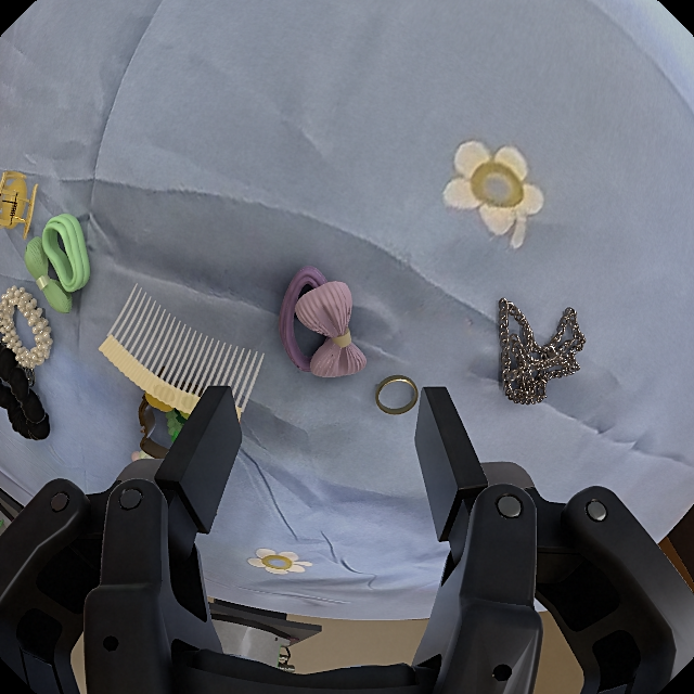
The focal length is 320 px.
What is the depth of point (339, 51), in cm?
9.4
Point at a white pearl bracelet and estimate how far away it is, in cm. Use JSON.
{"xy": [31, 360], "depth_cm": 14.1}
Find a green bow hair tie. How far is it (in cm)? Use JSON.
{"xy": [34, 264], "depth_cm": 10.7}
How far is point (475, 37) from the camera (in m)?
0.089
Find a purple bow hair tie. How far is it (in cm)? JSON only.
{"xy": [324, 318], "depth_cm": 12.9}
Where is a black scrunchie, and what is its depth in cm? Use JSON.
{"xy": [33, 412], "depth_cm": 14.8}
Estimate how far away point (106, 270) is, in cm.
13.5
